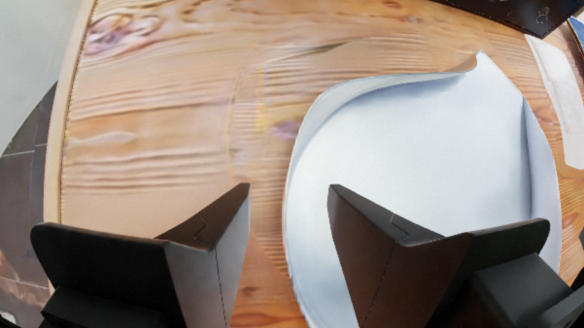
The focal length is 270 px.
How far is the whitish rectangular sheet seen at <560, 65> from the tool's pointing line, up or down, in the wrist camera image (centimeters)? Roughly is fine. 9 centimeters up
State the lateral offset of the whitish rectangular sheet seen at <560, 65> with respect to the gripper tips. In centimeters, please. Roughly is fine. 39 centimeters right
How far in front of the end effector tip, along its axis, is the whitish rectangular sheet seen at <560, 65> (centimeters)? Roughly is fine. 14 centimeters
How far does the hand need to go straight ahead to be even with point <508, 151> (centimeters)? Roughly is fine. 8 centimeters
Relative to my gripper, is point <508, 151> on the left or the right? right
